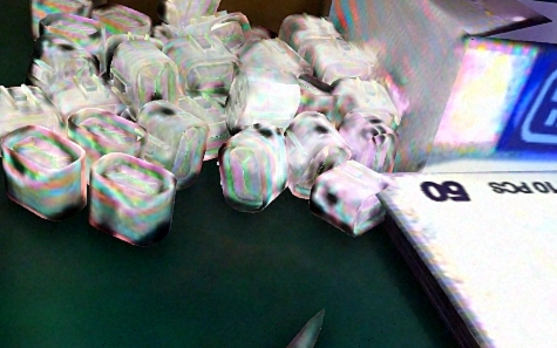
### Can you tell how far the white plastic cap seen at column 130, row 188 is from the camera?
[A] 4.4 cm [B] 14.2 cm [C] 25.3 cm [D] 7.9 cm
[C] 25.3 cm

### The white plastic cap seen at column 130, row 188 to pixel column 445, row 220, how far?
[A] 11.9 cm [B] 5.9 cm
[A] 11.9 cm

### distance from the white connector shell seen at column 42, row 162 to pixel column 392, row 137?
[A] 152.3 cm [B] 31.7 cm [C] 14.4 cm [D] 69.5 cm
[C] 14.4 cm

### Which is nearer to the camera, would you say: pixel column 77, row 149 or pixel column 353, row 127?
[A] pixel column 353, row 127 [B] pixel column 77, row 149
[B] pixel column 77, row 149

